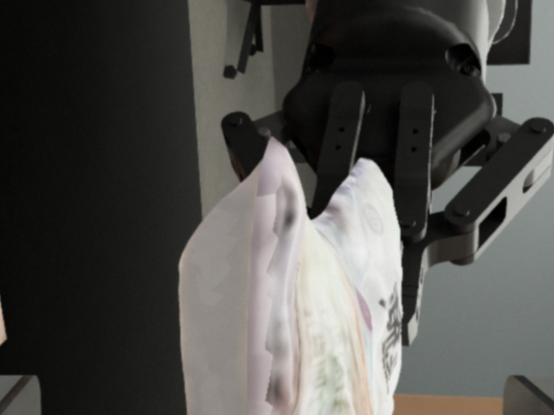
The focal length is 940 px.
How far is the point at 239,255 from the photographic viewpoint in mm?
147

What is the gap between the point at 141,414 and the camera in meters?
0.705

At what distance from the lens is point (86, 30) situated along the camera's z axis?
0.593 metres

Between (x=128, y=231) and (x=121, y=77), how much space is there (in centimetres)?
10.9

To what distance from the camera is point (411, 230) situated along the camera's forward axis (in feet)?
1.082

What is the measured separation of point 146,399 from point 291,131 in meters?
0.391

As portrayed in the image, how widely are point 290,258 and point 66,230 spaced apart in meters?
0.442

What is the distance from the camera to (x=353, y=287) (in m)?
0.221

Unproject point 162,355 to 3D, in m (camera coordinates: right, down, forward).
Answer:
(-0.092, 0.119, 0.752)

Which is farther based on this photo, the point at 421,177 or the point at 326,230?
the point at 421,177

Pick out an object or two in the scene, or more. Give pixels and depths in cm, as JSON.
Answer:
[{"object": "white snack bag", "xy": [281, 305], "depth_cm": 14.7}]

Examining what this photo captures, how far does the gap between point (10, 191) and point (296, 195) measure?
385 mm

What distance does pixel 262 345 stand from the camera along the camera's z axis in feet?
0.477

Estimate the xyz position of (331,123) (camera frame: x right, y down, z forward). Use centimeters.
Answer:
(2.1, -3.2, 36.1)

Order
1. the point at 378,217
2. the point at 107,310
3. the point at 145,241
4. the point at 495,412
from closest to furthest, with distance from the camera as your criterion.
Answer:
the point at 378,217
the point at 107,310
the point at 145,241
the point at 495,412

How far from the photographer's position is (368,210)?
0.287 m

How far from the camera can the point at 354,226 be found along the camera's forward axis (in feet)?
0.825

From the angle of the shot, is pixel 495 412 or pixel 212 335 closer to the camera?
pixel 212 335
